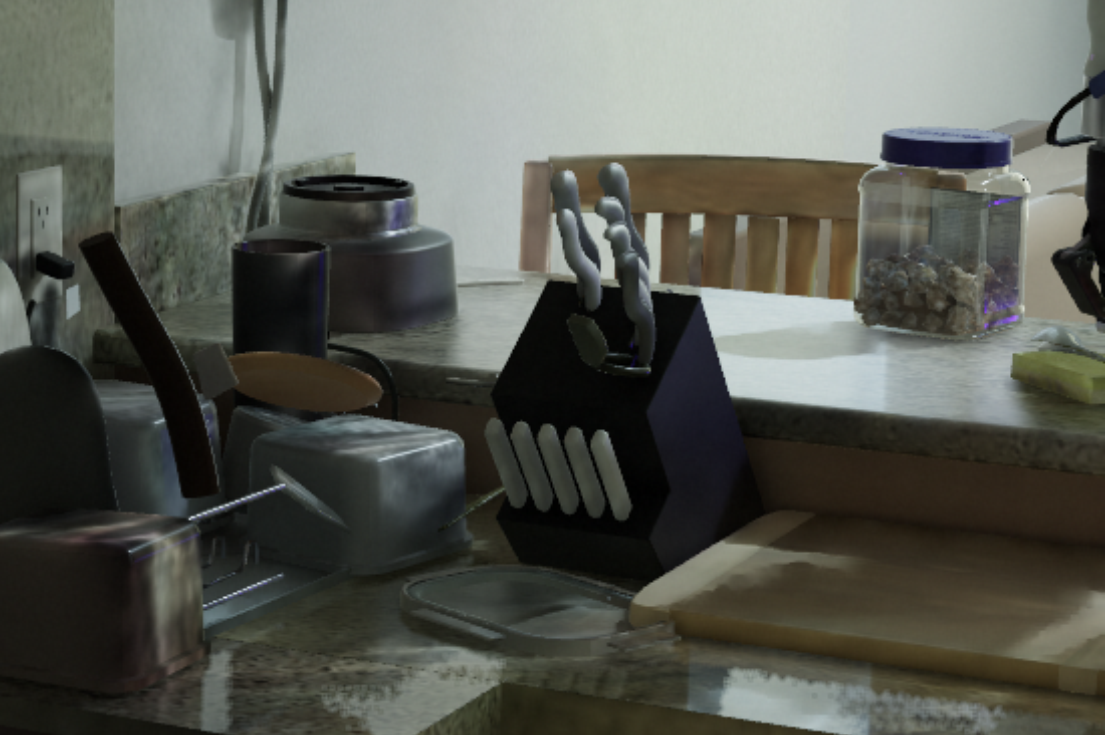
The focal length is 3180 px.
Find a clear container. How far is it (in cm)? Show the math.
Pixel: (911, 233)
Edges: (857, 247), (1026, 255)
Apparent size = √((1026 - 857)² + (255 - 247)²) = 169 px
True size ≈ 14.9 cm
Depth = focal length · true size / apparent size = 3180 · 14.9 / 169 = 280.4 cm
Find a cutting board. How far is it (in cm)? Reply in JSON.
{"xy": [836, 577], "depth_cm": 233.0}
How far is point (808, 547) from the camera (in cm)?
241.7
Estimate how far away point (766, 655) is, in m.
2.192
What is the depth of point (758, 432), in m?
2.498
